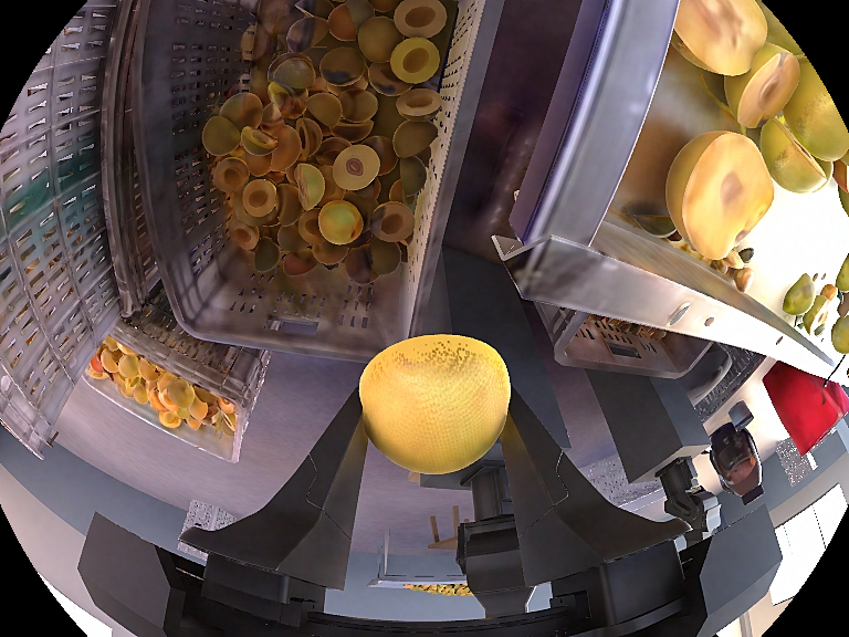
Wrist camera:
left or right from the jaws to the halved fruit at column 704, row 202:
Right
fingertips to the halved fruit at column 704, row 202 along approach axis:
3.9 centimeters
